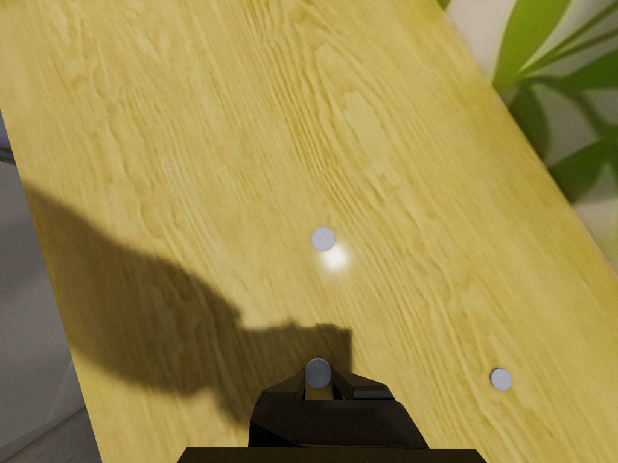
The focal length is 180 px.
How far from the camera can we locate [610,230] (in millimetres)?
178

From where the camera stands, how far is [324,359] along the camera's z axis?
18.3 centimetres

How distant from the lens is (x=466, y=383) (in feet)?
0.591

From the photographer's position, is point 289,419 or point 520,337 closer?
point 289,419

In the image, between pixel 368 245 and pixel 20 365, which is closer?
pixel 368 245

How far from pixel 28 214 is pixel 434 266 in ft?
5.772

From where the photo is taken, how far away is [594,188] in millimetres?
174

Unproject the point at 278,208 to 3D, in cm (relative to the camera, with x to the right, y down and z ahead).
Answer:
(-3.3, -2.5, 20.2)

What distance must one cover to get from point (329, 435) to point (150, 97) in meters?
0.341

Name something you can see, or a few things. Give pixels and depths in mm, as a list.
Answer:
- round grey disc (317, 369): 155 mm

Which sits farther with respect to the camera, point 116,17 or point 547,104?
point 116,17

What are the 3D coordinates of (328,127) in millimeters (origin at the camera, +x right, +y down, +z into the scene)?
(22, -120, 213)

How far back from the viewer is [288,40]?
228mm

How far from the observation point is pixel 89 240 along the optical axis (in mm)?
197

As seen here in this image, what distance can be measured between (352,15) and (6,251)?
1.766m

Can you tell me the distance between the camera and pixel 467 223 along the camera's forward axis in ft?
0.654

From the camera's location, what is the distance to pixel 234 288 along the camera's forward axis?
191 millimetres

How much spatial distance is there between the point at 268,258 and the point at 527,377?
28.1 centimetres
